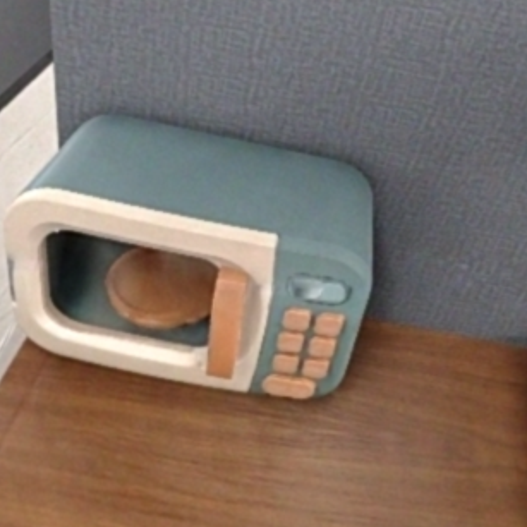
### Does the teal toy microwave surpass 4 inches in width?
Yes.

